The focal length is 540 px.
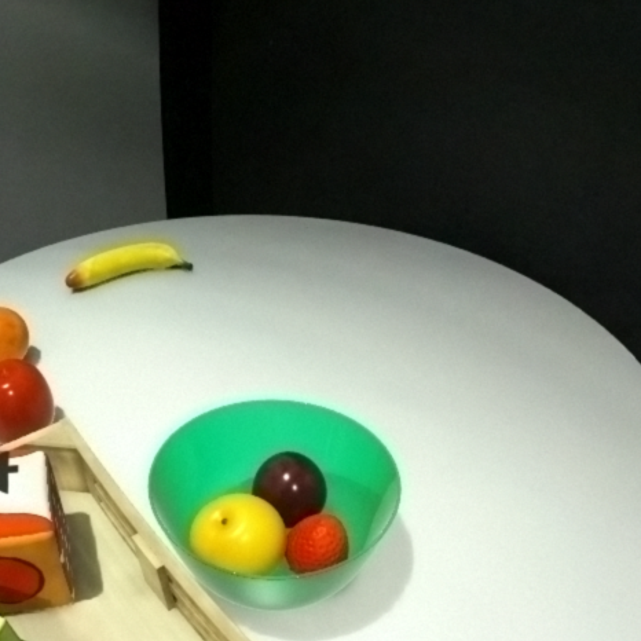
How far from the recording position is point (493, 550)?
0.36 metres

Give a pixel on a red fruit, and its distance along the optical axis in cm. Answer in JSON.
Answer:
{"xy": [25, 402], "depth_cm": 40.7}

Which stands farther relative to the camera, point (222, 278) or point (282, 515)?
point (222, 278)

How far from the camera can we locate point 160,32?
134.8 cm

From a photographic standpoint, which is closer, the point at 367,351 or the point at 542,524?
the point at 542,524

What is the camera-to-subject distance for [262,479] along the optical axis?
353 mm

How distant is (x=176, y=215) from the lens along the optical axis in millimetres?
1646

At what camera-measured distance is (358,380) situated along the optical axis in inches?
21.80

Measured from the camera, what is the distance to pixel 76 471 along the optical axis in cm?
37.3

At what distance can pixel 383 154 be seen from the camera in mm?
1141

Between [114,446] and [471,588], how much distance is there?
1.033 ft

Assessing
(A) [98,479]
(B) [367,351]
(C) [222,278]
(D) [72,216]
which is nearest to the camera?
(A) [98,479]

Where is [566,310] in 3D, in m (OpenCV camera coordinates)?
(0.355, -0.017, 0.730)

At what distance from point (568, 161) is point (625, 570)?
27.74 inches

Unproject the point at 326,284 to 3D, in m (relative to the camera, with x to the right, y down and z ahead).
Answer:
(0.009, -0.051, 0.756)

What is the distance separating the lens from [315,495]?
34.8 cm

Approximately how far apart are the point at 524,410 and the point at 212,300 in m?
0.41

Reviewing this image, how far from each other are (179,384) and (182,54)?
1262mm
